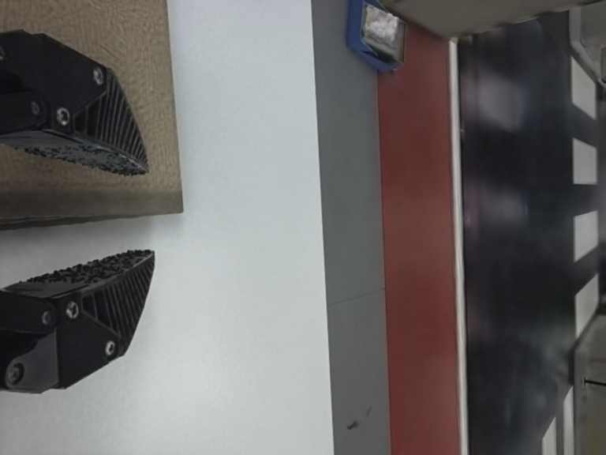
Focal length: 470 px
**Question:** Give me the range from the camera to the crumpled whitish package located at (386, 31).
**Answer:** Approximately 183.4 cm.

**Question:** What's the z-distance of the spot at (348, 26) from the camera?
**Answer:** Approximately 180.3 cm.

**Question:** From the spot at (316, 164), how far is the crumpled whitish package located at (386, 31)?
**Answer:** Approximately 168.4 cm.

